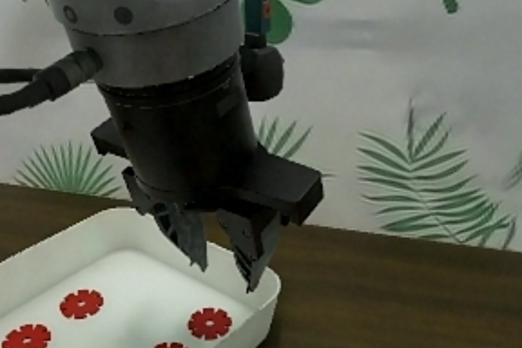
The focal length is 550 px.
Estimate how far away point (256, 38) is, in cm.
30.0
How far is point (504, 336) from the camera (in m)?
0.400
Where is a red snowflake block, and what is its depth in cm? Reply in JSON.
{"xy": [17, 341], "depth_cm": 38.3}
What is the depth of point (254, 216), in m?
0.275
